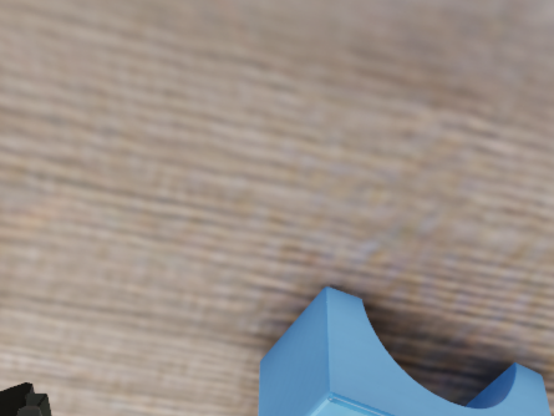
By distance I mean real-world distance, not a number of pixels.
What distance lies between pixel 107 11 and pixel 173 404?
10.9 centimetres

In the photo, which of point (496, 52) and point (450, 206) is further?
point (450, 206)

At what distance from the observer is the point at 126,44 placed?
0.184 metres

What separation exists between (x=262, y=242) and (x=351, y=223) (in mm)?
19

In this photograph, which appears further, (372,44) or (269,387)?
(269,387)

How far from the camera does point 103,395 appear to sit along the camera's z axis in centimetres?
25.1

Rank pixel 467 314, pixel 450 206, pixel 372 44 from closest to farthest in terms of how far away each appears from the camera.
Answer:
pixel 372 44
pixel 450 206
pixel 467 314

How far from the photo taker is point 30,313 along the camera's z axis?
0.761 feet

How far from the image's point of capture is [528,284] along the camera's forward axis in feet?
0.734

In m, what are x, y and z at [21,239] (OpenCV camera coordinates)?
(-0.053, 0.007, 0.217)

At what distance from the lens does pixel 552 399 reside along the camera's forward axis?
250 mm

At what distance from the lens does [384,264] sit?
0.220 meters

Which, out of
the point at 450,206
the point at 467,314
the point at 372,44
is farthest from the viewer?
the point at 467,314

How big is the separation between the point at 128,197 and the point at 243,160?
0.025 metres

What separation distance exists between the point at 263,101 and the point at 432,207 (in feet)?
0.139

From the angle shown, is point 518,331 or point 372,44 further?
point 518,331

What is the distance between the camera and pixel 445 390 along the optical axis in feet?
0.815

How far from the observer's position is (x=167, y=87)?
0.624 ft

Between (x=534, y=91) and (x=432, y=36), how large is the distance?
2.3 cm

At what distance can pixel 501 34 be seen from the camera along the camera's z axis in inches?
7.13

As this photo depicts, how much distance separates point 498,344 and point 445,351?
0.040 ft

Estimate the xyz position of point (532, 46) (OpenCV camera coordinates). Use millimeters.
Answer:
(45, -28, 183)

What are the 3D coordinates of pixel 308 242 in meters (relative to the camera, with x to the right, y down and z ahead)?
(0.006, 0.007, 0.216)
